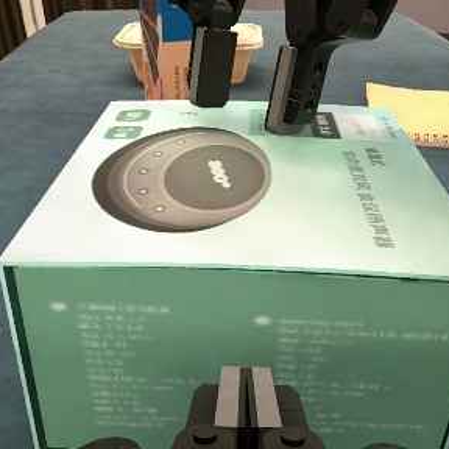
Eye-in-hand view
How should the TCP move vertically in its camera image, up or down, to point straight at point (208, 290)?
Options: up | down
-> up
Is point (208, 290) left or right of the gripper, and by how much?
-> 0.012 m left
how do i move the hand so it points straight at point (225, 251), left/right and up/down
Options: 0.006 m left / 0.039 m down | 0.006 m left / 0.039 m up
-> 0.006 m left / 0.039 m up
